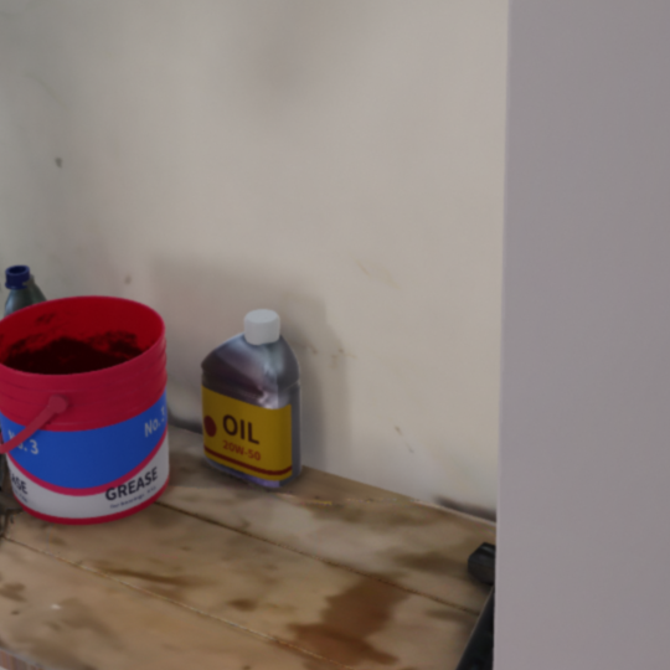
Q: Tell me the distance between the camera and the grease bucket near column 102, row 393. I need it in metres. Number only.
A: 1.52
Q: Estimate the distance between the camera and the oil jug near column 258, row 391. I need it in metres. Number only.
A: 1.61
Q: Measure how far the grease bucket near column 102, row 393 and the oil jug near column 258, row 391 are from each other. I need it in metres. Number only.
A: 0.18
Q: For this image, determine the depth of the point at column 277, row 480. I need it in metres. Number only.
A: 1.65
